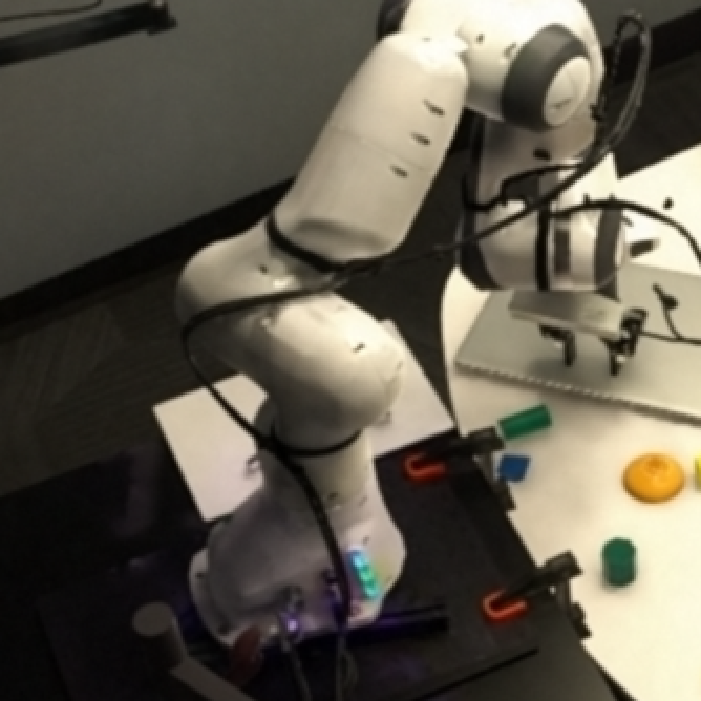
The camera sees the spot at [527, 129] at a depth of 1.93 m.
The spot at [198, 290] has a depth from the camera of 1.95 m.
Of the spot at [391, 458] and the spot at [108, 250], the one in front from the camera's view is the spot at [391, 458].
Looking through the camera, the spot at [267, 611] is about 2.11 m away.
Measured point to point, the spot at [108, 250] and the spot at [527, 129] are 1.96 m apart.
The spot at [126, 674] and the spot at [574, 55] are 0.78 m apart.
